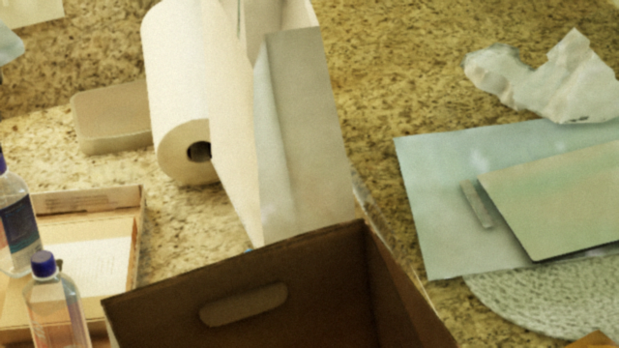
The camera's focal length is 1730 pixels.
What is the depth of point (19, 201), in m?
2.242
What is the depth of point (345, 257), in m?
1.968
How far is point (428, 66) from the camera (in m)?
2.492
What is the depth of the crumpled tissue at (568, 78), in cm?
242.8
